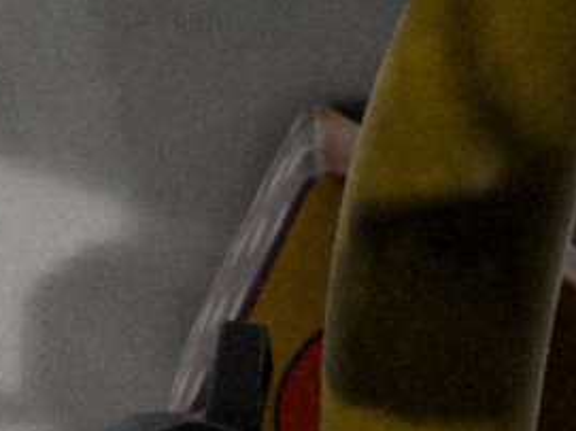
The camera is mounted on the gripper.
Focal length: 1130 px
1. How far is pixel (43, 381) from where the picture was taken?
30.2 centimeters
2. the yellow banana at (479, 126) or pixel (26, 153) nearer to camera
the yellow banana at (479, 126)
3. How far does pixel (368, 158) lie from the point of view of this shot?
18.0 centimeters
